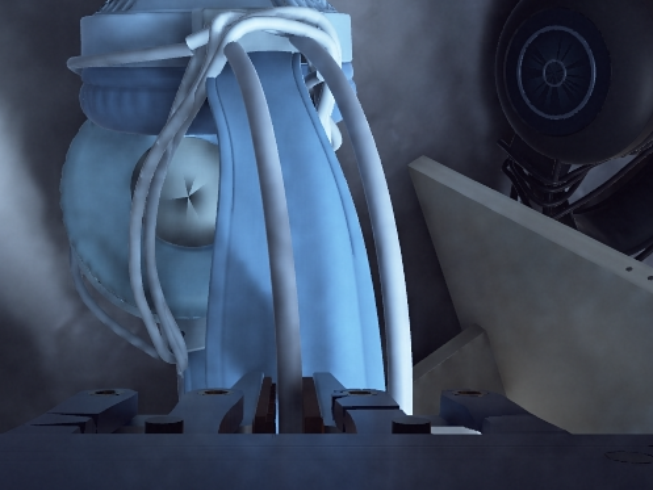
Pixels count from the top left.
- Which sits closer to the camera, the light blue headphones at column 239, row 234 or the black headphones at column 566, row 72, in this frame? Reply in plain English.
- The light blue headphones, by the look of it.
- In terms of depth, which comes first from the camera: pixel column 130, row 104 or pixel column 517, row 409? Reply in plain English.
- Pixel column 517, row 409 sits closer.
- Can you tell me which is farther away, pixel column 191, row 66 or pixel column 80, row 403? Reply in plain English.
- Pixel column 191, row 66 is farther.
